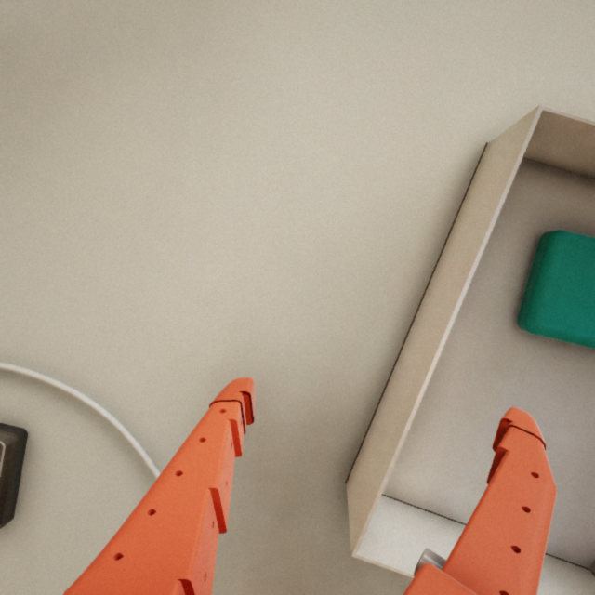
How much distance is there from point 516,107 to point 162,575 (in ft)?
0.672

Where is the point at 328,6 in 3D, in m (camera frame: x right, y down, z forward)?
(0.013, -0.120, 0.200)

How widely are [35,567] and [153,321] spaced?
0.429ft

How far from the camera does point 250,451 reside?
0.708 feet

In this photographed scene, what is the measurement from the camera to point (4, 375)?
0.220 metres

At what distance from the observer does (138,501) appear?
0.724ft

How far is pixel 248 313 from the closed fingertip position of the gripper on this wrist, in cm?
8.0

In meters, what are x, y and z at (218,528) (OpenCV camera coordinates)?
(-0.018, 0.052, 0.109)

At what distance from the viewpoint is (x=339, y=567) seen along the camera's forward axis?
8.57 inches

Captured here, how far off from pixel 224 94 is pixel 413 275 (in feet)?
0.365

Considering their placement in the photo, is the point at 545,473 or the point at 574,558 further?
the point at 574,558

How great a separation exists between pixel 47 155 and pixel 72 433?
125mm

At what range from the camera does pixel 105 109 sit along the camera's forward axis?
208 mm

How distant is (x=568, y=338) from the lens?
0.187m

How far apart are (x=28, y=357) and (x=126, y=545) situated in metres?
0.159

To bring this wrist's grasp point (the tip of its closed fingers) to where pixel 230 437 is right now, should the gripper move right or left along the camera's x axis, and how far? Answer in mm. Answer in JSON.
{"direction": "left", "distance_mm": 17}

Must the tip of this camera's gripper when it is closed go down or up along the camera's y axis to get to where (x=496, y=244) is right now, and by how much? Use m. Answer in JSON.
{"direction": "up", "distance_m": 0.046}

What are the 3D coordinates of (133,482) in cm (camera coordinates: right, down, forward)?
(-7.5, 8.5, 22.0)

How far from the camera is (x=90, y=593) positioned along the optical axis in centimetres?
8.0

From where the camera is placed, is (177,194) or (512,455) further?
(177,194)

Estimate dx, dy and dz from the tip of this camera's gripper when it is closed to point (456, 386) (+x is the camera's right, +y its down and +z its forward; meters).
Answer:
(0.067, 0.013, 0.069)

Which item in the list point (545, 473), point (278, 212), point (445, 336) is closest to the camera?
point (545, 473)

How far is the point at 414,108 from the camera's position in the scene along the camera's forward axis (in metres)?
0.201

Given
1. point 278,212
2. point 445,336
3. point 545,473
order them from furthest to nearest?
point 278,212 → point 445,336 → point 545,473

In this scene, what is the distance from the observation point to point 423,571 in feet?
0.245

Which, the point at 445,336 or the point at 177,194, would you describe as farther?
the point at 177,194

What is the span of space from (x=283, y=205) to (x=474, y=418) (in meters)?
0.122
